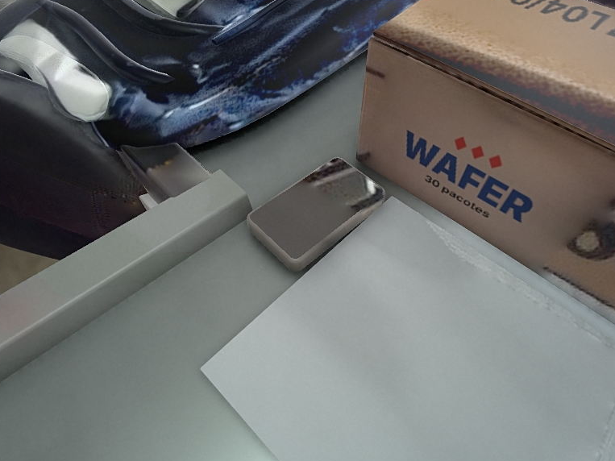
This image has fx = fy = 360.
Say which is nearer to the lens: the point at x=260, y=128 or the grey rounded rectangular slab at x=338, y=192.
The grey rounded rectangular slab at x=338, y=192.
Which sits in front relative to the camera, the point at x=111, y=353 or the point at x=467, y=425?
The point at x=467, y=425.
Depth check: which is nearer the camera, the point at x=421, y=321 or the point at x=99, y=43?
The point at x=421, y=321.
